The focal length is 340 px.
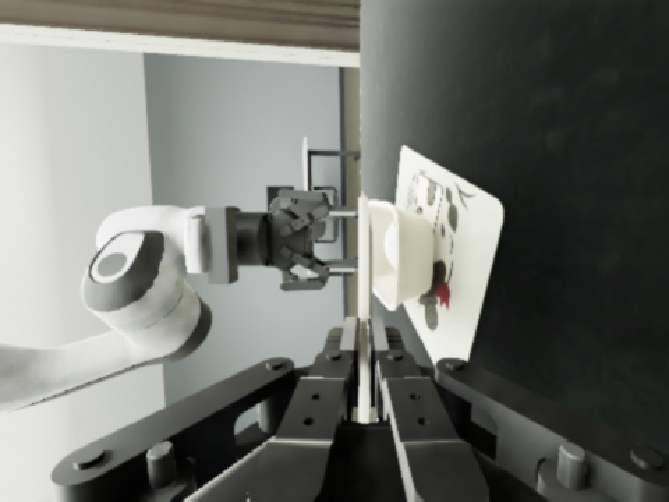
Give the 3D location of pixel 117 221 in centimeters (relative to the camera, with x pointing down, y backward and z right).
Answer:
(-3.9, -46.9, -28.1)

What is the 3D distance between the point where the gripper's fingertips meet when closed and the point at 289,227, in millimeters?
310

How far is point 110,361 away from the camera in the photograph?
46.8cm

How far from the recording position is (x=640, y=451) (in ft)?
0.212

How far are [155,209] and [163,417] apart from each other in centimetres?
44.3

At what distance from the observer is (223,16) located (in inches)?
36.96

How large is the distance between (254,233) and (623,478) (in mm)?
410

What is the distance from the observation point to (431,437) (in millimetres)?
67

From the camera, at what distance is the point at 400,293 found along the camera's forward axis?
35.3cm

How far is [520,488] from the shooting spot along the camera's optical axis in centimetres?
6.1

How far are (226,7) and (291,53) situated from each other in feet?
0.633

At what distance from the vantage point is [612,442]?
0.069 meters

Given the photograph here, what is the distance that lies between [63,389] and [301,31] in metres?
0.982

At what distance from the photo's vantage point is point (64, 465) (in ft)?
0.238

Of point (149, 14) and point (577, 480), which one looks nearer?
point (577, 480)

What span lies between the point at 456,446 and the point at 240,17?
113.9 centimetres

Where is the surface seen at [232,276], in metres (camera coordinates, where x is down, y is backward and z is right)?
(0.031, -0.413, -0.119)

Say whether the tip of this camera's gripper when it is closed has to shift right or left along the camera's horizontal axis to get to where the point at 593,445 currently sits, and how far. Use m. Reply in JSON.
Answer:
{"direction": "right", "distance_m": 0.042}

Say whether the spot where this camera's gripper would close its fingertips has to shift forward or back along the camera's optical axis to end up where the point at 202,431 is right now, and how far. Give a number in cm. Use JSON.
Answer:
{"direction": "back", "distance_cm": 6.6}

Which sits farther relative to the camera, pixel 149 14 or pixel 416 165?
pixel 149 14

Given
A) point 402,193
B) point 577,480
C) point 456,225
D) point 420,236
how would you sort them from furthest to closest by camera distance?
point 402,193
point 420,236
point 456,225
point 577,480

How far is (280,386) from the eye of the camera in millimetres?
103

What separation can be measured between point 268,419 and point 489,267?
0.696 ft

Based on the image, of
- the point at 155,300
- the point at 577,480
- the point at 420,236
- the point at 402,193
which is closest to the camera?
the point at 577,480

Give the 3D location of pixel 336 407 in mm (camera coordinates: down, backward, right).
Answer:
(36, -78, 1)

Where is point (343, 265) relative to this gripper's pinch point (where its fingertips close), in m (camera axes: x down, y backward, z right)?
(-0.021, -0.305, 0.000)

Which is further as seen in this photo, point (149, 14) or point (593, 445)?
point (149, 14)
